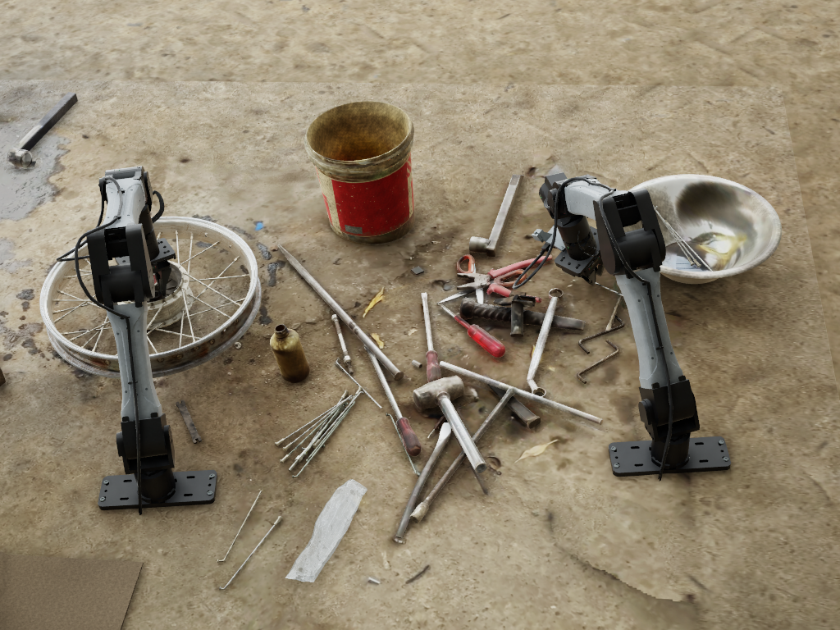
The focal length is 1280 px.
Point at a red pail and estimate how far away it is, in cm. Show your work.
Location: (380, 167)
Edges: (358, 101), (360, 241)
Apparent size = sqrt((360 - 358)**2 + (241 - 101)**2) = 140 px
Real size ~ 29.4 cm
Depth = focal length * real size / apparent size = 1280 * 29.4 / 140 = 268.8 cm
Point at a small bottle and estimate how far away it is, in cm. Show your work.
Location: (297, 361)
Edges: (279, 324), (299, 382)
Apparent size = sqrt((299 - 279)**2 + (382 - 324)**2) = 61 px
Real size ~ 12.0 cm
Depth = focal length * real size / apparent size = 1280 * 12.0 / 61 = 251.8 cm
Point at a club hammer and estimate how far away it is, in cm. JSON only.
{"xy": [426, 396], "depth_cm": 229.3}
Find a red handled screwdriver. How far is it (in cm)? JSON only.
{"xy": [404, 427], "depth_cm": 225.4}
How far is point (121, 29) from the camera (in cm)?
344.3
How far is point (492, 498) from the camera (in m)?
2.155
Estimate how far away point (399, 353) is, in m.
2.435
